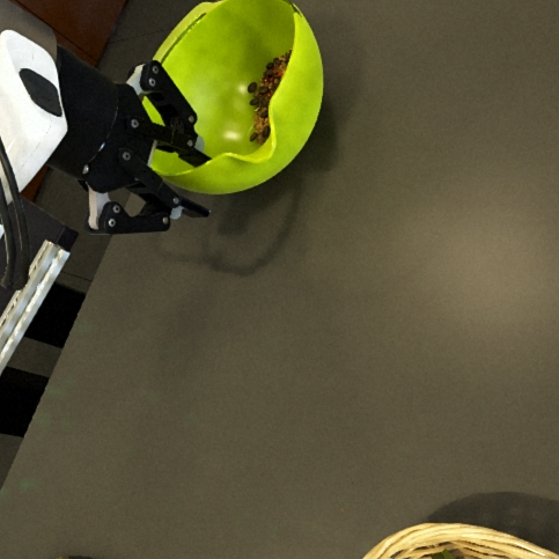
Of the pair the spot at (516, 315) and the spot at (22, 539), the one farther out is the spot at (22, 539).
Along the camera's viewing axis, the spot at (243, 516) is seventeen inches out.
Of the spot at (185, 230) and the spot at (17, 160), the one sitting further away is the spot at (185, 230).
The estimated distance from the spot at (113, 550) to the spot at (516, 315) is fifteen inches.
